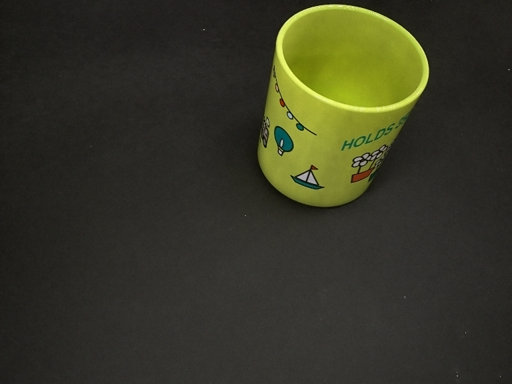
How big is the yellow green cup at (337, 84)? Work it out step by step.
True span ≈ 12.3 cm
Opposite edges: (277, 189), (378, 13)
Span in the image = √((378 - 277)² + (189 - 13)²) = 203 px
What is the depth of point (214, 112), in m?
0.36
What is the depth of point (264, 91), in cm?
38.2
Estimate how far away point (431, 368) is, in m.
0.28
